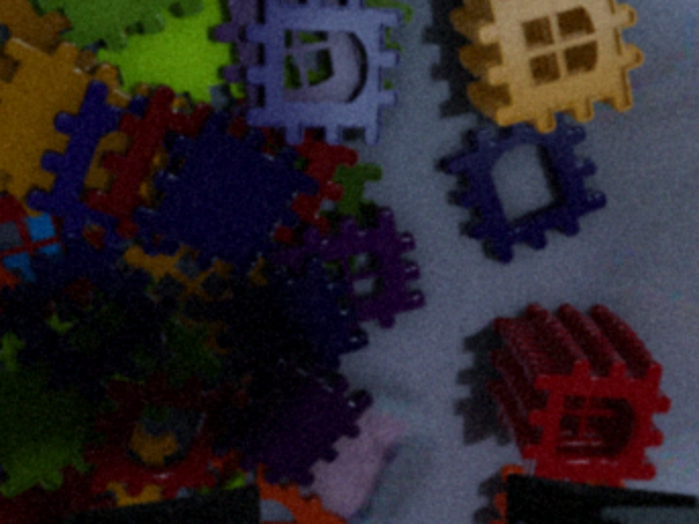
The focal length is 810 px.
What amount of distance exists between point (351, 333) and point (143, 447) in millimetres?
95

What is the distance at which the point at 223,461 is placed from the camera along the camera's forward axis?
34.1cm

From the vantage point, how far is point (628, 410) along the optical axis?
308mm

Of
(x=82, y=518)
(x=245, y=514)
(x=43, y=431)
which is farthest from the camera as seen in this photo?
(x=43, y=431)

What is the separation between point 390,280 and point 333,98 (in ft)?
0.242

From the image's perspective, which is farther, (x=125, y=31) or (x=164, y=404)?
(x=164, y=404)

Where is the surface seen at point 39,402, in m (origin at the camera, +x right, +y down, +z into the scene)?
(-0.116, 0.052, 0.313)

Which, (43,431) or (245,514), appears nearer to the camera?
(245,514)

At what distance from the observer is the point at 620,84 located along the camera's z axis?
275mm

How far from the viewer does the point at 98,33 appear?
0.892 ft

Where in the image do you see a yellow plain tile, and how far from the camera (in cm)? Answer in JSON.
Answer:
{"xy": [1, 139], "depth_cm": 26.6}

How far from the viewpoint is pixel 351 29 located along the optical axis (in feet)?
0.919

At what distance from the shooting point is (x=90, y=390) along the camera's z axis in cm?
30.5

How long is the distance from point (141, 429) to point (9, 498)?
61 mm

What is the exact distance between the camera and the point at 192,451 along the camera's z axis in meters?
0.328

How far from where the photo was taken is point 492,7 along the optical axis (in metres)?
0.260

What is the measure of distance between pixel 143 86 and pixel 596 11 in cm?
15.6

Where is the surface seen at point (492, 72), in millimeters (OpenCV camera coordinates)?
(49, -64, 269)
